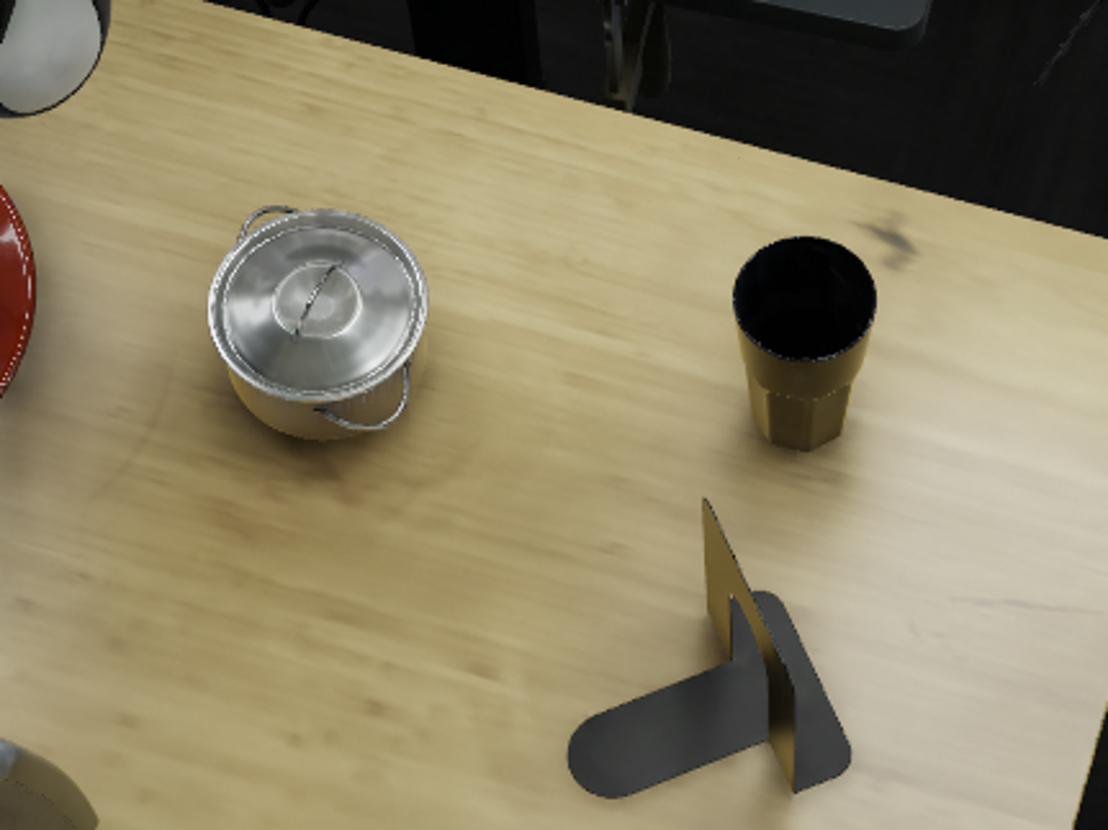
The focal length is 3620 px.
Question: how far the black plastic cup at 826,309 from the silver pot lid at 289,319
Options: 1.8 ft | 1.0 ft
Answer: 1.0 ft

Question: What's the actual width of the silver pot lid?
Options: 0.2 ft | 0.4 ft
Answer: 0.4 ft

Question: What's the black plastic cup's width?
Options: 0.5 ft | 0.2 ft
Answer: 0.2 ft

Question: Give me the range from the camera to the black plastic cup.
Options: 6.5 ft | 13.2 ft | 54.0 ft | 26.7 ft
Answer: 6.5 ft

